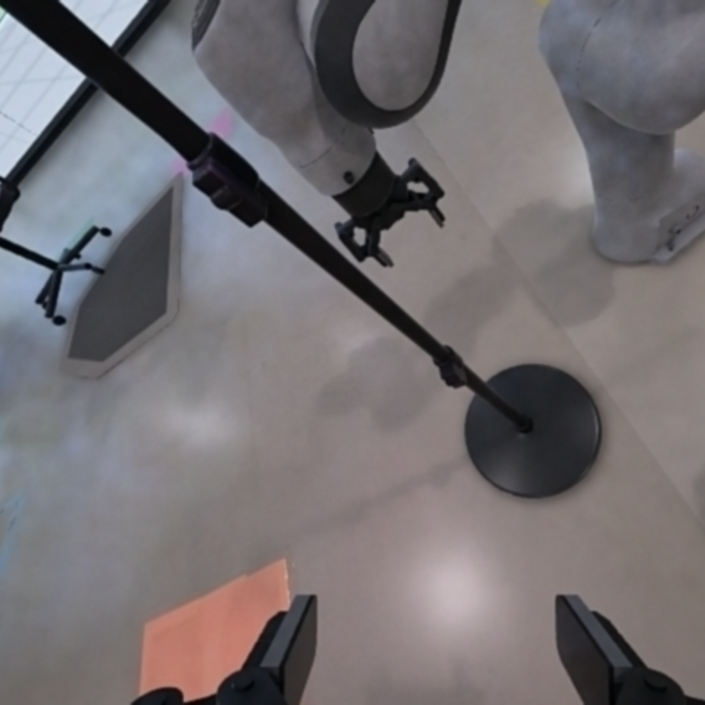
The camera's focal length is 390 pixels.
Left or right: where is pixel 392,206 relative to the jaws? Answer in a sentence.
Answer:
The side of the gripper that pixel 392,206 is on is the left.
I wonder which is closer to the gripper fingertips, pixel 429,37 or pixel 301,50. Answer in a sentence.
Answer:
Comparing pixel 429,37 with pixel 301,50, the fingertips are nearer to pixel 429,37.
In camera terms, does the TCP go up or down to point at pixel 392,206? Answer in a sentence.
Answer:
To be aimed dead at pixel 392,206, I should move in my camera view up.
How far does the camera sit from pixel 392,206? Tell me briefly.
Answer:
The camera's distance to pixel 392,206 comes out to 49 centimeters.
